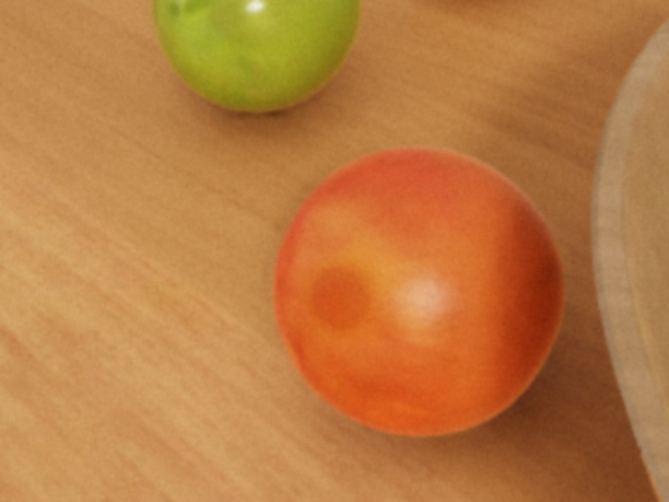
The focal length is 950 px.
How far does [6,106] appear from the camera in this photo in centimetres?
40.5

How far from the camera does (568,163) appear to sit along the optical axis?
1.238 feet

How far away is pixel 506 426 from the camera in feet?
0.956

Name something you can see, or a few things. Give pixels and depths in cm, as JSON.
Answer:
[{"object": "reddish fruit", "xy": [388, 326], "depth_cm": 23.6}]

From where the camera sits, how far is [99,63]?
429 mm

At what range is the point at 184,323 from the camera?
0.318 metres

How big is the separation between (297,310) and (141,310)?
0.298ft

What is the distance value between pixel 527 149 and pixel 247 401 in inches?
6.34

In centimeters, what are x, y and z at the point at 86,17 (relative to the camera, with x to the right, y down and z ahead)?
(-12.4, -11.6, 45.8)

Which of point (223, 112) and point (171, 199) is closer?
point (171, 199)

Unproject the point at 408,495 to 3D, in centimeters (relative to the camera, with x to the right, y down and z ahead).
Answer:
(2.0, 6.9, 27.4)

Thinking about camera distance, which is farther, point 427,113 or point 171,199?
point 427,113

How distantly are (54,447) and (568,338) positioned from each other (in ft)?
0.544

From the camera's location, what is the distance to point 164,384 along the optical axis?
0.985 feet

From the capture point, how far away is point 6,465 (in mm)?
278

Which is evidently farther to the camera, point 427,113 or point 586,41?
point 586,41

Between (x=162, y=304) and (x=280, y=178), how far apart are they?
0.077 meters

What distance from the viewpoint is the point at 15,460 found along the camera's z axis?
0.279 m
